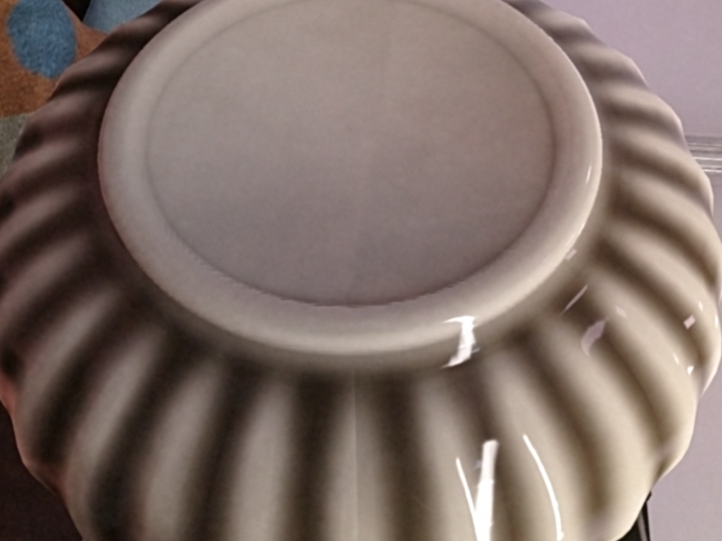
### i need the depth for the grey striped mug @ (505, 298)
0.068 meters

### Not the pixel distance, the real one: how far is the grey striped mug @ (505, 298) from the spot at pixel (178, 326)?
0.032 meters

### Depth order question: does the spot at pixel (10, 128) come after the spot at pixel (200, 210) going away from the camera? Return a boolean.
true

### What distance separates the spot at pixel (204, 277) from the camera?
0.068 meters

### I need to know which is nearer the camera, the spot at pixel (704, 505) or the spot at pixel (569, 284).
the spot at pixel (569, 284)

